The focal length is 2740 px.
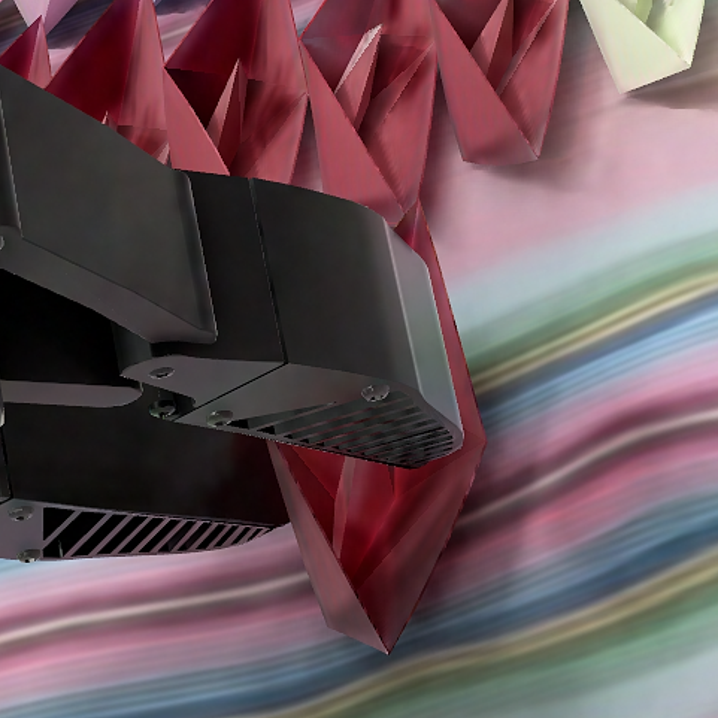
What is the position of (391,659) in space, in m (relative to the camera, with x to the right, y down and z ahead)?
(0.005, 0.045, 0.413)

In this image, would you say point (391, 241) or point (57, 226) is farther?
point (391, 241)

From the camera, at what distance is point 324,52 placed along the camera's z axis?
533 millimetres

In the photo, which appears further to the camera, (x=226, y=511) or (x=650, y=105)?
(x=650, y=105)

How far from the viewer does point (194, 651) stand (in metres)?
0.435

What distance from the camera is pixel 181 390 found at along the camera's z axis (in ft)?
1.181

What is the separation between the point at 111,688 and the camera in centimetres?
43.5

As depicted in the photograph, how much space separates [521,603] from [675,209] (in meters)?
0.091

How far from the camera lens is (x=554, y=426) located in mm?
438

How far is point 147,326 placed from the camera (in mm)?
342

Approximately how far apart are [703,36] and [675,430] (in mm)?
108

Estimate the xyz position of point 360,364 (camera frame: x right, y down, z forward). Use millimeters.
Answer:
(0, 1, 369)

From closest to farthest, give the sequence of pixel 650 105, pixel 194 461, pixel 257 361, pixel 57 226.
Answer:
1. pixel 57 226
2. pixel 257 361
3. pixel 194 461
4. pixel 650 105

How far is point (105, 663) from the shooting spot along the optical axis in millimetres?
441

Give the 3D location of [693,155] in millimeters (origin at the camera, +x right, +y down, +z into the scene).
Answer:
(58, -35, 478)

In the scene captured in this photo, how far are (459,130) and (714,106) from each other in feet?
0.158

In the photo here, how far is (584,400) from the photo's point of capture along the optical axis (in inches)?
17.29

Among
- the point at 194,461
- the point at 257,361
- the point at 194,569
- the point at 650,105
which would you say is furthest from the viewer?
the point at 650,105

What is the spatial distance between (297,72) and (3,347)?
0.205 metres

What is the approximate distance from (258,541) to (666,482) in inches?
2.92

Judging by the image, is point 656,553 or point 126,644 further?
point 126,644

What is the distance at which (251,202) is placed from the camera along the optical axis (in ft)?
1.199
